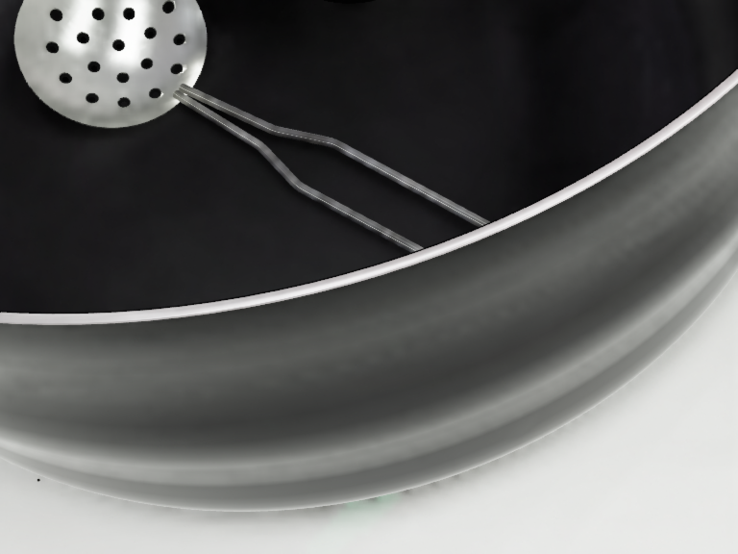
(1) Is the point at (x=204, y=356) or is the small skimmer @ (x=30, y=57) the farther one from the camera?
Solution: Of the point at (x=204, y=356) and the small skimmer @ (x=30, y=57), the camera is farther from the small skimmer @ (x=30, y=57).
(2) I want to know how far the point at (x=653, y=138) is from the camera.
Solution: The camera sees the point at (x=653, y=138) at a depth of 0.140 m.
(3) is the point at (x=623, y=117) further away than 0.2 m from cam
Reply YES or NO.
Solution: YES.
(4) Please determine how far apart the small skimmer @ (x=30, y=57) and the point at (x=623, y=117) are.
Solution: As the crow flies, the small skimmer @ (x=30, y=57) to the point at (x=623, y=117) is 0.155 m.
